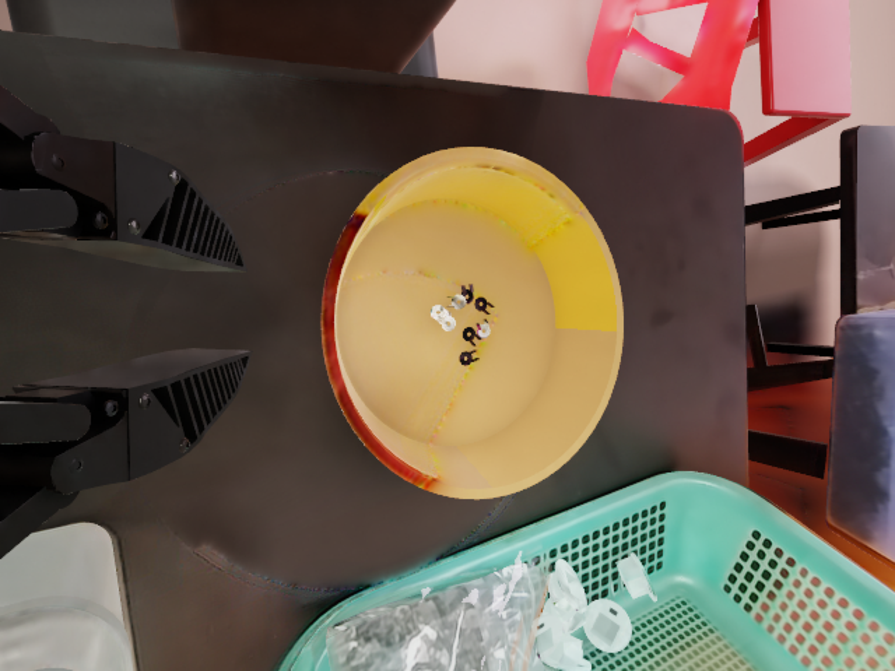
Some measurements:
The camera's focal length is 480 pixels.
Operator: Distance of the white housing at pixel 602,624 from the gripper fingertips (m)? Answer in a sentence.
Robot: From the end effector fingertips to the white housing at pixel 602,624 it is 0.387 m.
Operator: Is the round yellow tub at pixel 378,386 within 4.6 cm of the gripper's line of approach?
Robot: no
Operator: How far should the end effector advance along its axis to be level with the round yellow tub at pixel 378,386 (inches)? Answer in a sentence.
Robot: In the gripper's forward direction, the gap from the tips to the round yellow tub at pixel 378,386 measures 5.1 in.
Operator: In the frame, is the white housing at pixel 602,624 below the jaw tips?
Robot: Yes.
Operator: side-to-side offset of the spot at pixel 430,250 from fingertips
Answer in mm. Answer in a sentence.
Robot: The left-right offset of the spot at pixel 430,250 with respect to the end effector is 63 mm right.
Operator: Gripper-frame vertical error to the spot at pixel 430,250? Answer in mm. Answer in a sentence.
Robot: In the gripper's frame, the vertical correction needed to align with the spot at pixel 430,250 is 37 mm up.
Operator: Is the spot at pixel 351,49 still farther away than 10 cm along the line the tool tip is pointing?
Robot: yes
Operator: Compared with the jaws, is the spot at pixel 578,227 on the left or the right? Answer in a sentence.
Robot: Relative to the gripper, the spot at pixel 578,227 is on the right.
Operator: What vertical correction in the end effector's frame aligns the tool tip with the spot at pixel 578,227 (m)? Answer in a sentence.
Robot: The up/down offset of the spot at pixel 578,227 from the tool axis, in the end effector's frame, is 0.052 m up.
